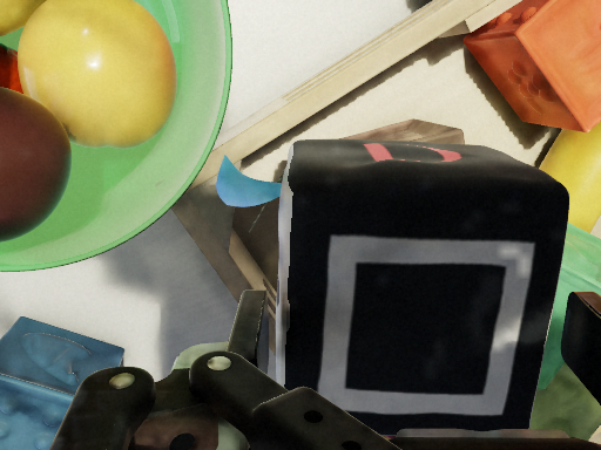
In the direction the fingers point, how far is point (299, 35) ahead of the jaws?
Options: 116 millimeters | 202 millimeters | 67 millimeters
116 millimeters
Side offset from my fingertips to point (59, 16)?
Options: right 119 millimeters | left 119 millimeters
left 119 millimeters
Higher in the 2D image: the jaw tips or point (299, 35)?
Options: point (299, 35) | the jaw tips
point (299, 35)
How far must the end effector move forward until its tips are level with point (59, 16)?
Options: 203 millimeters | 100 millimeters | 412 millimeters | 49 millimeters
49 millimeters
